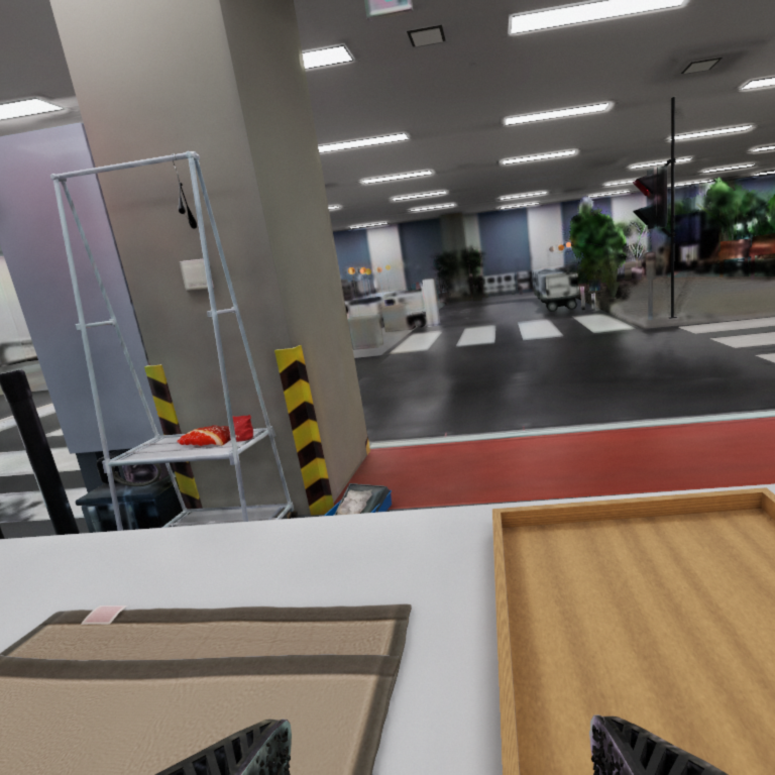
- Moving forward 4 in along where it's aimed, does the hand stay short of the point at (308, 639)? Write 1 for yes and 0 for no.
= 1
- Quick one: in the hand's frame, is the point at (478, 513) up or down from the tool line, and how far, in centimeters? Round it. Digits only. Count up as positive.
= -12
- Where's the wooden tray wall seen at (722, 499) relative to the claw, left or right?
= right
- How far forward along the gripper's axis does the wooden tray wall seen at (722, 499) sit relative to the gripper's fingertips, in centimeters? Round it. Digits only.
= 34
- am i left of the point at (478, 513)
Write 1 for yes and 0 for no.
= 1
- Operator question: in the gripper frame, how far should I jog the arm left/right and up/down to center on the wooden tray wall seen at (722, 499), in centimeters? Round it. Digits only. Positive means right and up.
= 25, -8
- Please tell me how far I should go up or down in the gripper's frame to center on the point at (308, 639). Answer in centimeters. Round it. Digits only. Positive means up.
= -15
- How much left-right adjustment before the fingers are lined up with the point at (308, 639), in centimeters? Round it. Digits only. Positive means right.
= -11
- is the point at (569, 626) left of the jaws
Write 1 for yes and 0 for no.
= 0
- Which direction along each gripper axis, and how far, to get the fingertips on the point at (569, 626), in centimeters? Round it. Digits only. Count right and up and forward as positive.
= 8, -13, 22
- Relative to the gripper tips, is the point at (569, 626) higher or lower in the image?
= higher
